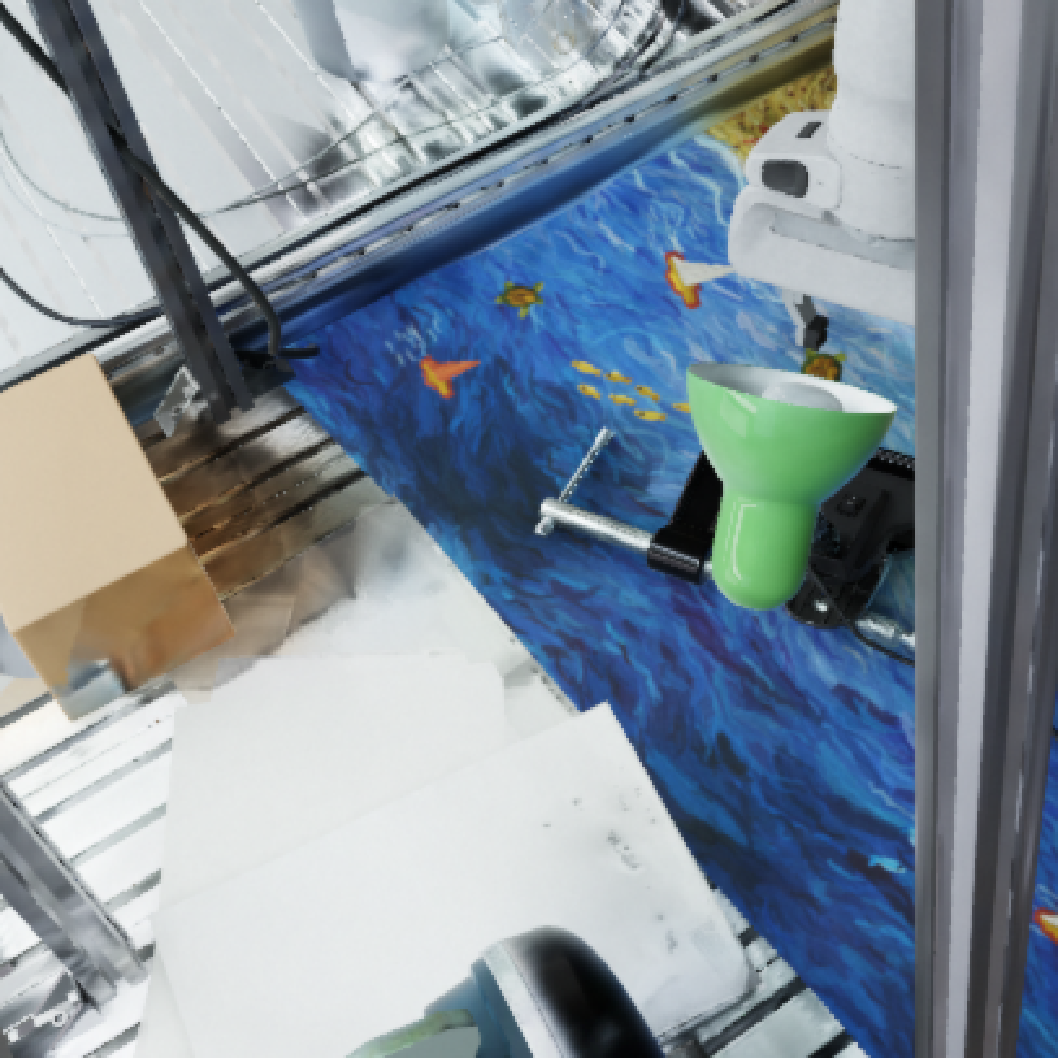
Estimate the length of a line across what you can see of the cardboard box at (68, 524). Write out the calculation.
Actual size: about 21.7 cm
Edge pixels: (2, 392), (148, 683)
Size in the image = sqrt((148 - 2)^2 + (683 - 392)^2) = 326 px
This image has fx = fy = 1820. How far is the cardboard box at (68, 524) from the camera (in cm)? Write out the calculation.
Distance from the camera = focal length * actual size / size in the image = 1820 * 21.7 / 326 = 121.1 cm
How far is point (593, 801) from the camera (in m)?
1.12
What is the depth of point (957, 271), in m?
0.40
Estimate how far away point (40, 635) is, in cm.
110.5
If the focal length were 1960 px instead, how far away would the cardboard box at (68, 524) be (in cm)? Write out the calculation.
Distance from the camera = focal length * actual size / size in the image = 1960 * 21.7 / 326 = 130.5 cm
